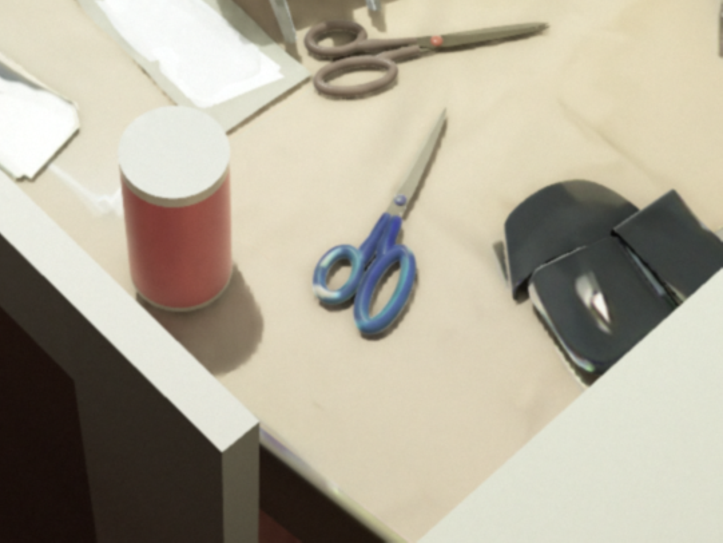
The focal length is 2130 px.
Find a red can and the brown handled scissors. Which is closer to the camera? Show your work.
Red can: at (166, 153), depth ≈ 152.5 cm
Brown handled scissors: at (479, 35), depth ≈ 177.9 cm
Comparison: 152.5 < 177.9
Answer: red can
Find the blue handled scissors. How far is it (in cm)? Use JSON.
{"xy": [377, 241], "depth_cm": 166.3}
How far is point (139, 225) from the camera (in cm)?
155.3
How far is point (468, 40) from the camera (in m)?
1.776
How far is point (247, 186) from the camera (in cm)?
170.3
